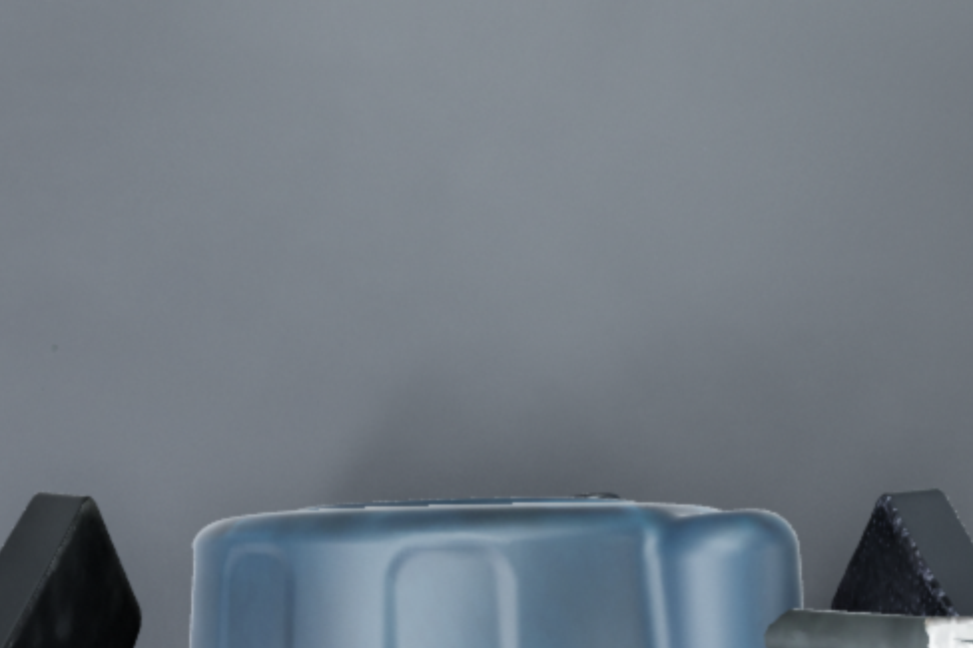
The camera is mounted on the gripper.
How should I move — left/right, up/down — so the gripper aims at point (198,300)? In cm, please. Number only. Positive means right and down.
[-5, +0]

Lateral shift needed to align the end effector with point (435,351)? In cm, please. Number only. Positive means right.
-1

Question for the scene: gripper goes 8cm ahead in its facing direction — is point (489,333) still beyond it?
no

Distance the end effector must still advance to come level with point (198,300)? In cm, please. Number only.
4

